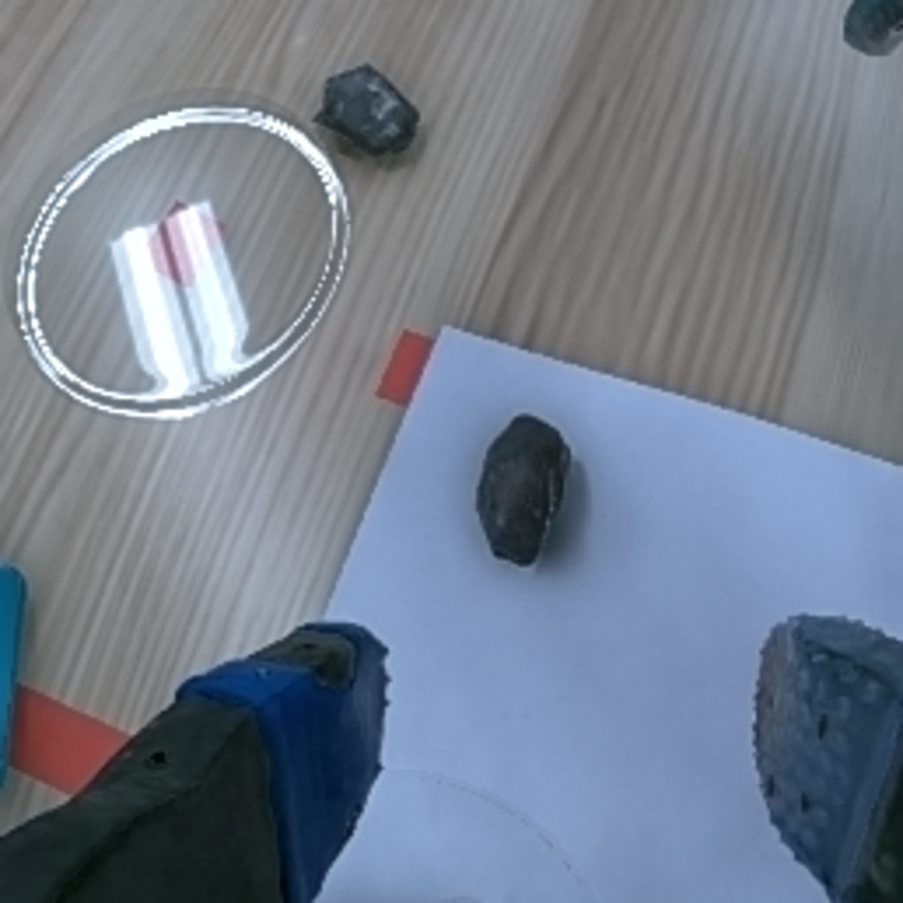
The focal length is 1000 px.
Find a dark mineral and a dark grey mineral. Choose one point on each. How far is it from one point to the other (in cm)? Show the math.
Dark mineral: at (512, 512), depth: about 20.8 cm
Dark grey mineral: at (355, 117), depth: about 25.1 cm
Difference in the image plane: about 11.1 cm
Depth difference = 25.1 - 20.8 = 4.3 cm
Straight-line distance = sqrt(difference in the image plane^2 + depth difference^2) = sqrt(11.1^2 + 4.3^2) = 11.9 cm
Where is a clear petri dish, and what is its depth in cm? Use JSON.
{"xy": [120, 278], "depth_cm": 25.2}
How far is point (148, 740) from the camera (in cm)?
8.0
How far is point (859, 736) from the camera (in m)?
0.091
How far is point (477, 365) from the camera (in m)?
0.238
